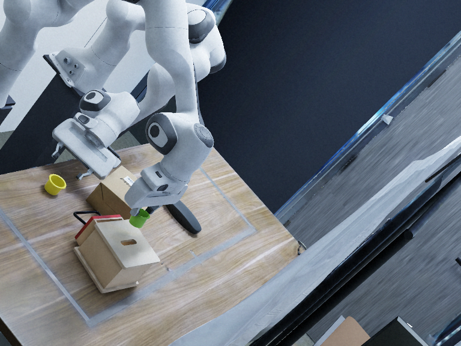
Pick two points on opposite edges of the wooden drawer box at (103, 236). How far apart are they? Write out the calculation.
Real span ≈ 25.0 cm
Opposite edges: (86, 210), (136, 285)
Apparent span = √((136 − 86)² + (285 − 210)²) = 90 px
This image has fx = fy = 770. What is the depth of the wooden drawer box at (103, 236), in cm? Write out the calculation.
Distance from the camera = focal length × real span / apparent span = 770 × 25.0 / 90 = 213.9 cm
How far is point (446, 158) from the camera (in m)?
2.62
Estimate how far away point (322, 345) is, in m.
2.65
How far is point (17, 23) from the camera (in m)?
2.06
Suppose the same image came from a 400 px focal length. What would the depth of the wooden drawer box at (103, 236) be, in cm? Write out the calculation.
Distance from the camera = focal length × real span / apparent span = 400 × 25.0 / 90 = 111.1 cm
